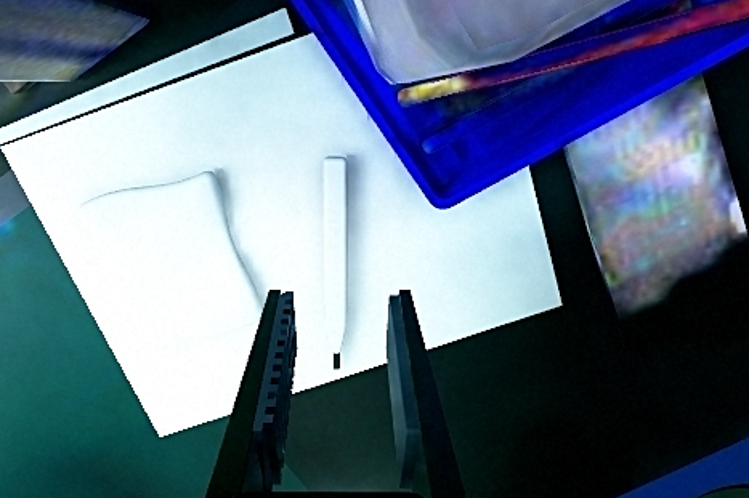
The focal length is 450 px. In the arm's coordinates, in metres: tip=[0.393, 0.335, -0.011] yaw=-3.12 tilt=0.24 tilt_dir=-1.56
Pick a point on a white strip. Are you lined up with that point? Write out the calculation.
White strip: at (157, 71)
Going straight down, the gripper lands at: (341, 259)
Gap right in the image ≈ -0.071 m
Gap up in the image ≈ 0.076 m
Image right, in the arm's axes = (cos(yaw), sin(yaw)) = (cos(-3.12), sin(-3.12)) = (-1.000, -0.022)
Image up, in the arm's axes = (-sin(yaw), cos(yaw)) = (0.022, -1.000)
Move = gap right · image right + gap up · image up = -0.071 · (-1.000, -0.022) + 0.076 · (0.022, -1.000) = (0.073, -0.074) m
New position = tip + move = (0.393, 0.335) + (0.073, -0.074) = (0.466, 0.261) m
Distance to move = √(0.073² + (-0.074)²) = 0.104 m
Lined up (within 0.02 m)? 0.104 ≥ 0.02, so no
